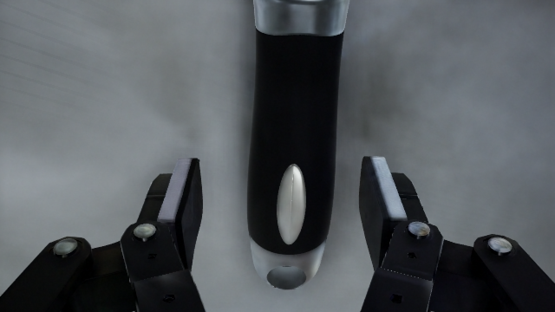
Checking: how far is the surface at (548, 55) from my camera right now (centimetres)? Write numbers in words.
Seventeen centimetres
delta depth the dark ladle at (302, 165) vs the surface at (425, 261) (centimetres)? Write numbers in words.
Three centimetres
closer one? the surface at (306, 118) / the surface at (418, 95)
The surface at (306, 118)
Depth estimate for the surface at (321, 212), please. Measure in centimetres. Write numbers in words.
Eighteen centimetres
